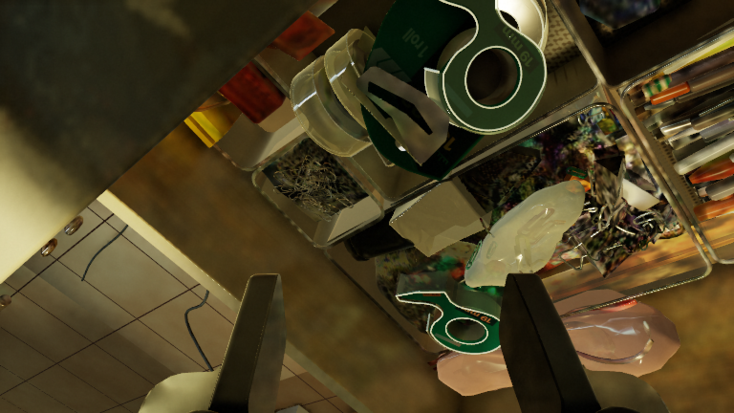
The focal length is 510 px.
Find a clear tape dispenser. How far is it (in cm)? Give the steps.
Location: (351, 53)
Edges: (334, 44), (433, 152)
Size in the image = sqrt((433 - 334)^2 + (152 - 44)^2) = 147 px
True size ≈ 8.6 cm
Depth = focal length * true size / size in the image = 510 * 8.6 / 147 = 29.8 cm
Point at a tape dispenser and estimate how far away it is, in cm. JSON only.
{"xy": [446, 288], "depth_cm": 37.0}
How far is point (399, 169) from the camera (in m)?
0.375
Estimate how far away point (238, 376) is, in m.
0.090
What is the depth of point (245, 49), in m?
0.136
